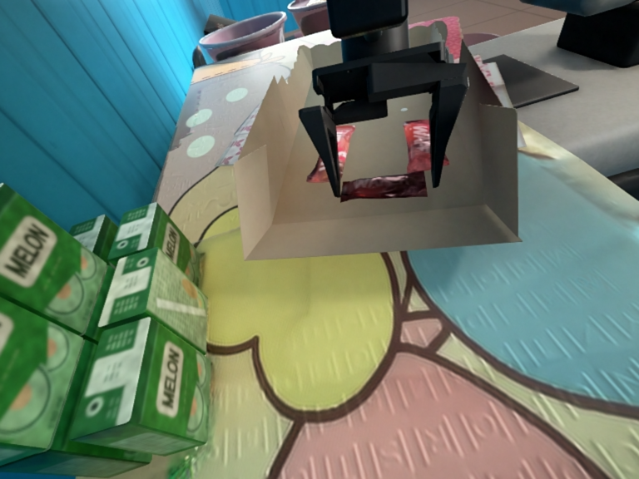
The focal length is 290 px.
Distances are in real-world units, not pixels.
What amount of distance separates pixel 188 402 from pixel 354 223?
0.174 metres

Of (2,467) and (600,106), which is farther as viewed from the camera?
(600,106)

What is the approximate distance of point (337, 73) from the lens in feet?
0.764

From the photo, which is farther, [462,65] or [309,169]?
[309,169]

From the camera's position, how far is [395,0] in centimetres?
14.9

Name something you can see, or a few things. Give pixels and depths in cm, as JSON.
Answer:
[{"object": "pink basin", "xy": [236, 32], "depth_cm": 88.4}, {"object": "wafer packet", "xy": [413, 186], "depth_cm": 26.1}, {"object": "drink carton", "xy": [170, 393], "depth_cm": 15.4}]

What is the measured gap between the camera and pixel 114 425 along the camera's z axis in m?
0.124

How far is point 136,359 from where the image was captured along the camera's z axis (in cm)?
14.2

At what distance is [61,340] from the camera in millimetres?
143

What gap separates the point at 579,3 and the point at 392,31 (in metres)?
0.407

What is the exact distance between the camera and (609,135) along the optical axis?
39.9cm

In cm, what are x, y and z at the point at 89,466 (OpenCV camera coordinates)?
(-11.7, 11.5, 14.9)

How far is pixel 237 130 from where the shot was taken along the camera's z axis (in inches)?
16.92

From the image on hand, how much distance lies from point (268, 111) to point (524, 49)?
636 mm

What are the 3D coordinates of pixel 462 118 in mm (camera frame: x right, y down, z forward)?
(144, -123, 296)

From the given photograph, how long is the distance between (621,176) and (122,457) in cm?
67.5

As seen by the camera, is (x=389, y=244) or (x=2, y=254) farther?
(x=389, y=244)

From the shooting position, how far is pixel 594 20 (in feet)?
1.667
